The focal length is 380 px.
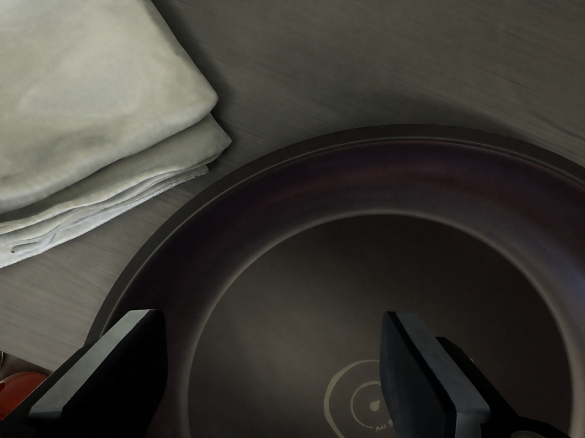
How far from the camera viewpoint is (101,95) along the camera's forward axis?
0.591 ft

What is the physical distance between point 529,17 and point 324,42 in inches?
4.65

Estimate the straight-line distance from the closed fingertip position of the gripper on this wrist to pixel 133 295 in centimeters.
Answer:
10.7

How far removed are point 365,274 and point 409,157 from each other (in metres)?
0.074

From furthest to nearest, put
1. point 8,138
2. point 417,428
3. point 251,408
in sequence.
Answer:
point 251,408
point 8,138
point 417,428

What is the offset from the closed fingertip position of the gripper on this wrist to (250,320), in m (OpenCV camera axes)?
(-0.020, 0.030, 0.131)

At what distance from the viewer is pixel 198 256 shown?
205mm

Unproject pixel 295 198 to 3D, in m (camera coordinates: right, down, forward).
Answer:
(0.002, -0.011, 0.210)

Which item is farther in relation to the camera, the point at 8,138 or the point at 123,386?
the point at 8,138

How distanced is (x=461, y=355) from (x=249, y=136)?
176 millimetres

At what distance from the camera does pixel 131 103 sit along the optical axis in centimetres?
18.1

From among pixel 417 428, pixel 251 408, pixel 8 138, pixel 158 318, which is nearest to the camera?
pixel 417 428

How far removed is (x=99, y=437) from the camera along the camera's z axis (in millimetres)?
61

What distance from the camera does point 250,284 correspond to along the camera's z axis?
0.738 feet

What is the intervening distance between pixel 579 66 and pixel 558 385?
0.187 metres

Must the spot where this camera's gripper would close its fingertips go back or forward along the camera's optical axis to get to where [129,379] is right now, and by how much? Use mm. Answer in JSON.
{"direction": "back", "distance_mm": 23}

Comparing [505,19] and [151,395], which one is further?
[505,19]

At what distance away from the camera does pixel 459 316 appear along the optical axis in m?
0.225

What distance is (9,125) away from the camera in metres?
0.171

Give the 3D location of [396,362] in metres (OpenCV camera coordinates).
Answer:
(0.021, 0.029, 0.077)

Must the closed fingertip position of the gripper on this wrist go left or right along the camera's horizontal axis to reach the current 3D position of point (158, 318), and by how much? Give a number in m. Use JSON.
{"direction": "left", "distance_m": 0.026}

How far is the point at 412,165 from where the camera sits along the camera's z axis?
19.5cm

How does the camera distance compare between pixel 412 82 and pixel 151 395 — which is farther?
pixel 412 82

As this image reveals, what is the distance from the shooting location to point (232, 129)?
224 mm

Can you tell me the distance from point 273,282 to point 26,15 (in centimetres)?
18.4

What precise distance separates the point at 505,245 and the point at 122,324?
21.3 centimetres

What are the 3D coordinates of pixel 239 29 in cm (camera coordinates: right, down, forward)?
(-3.0, -10.9, 22.0)
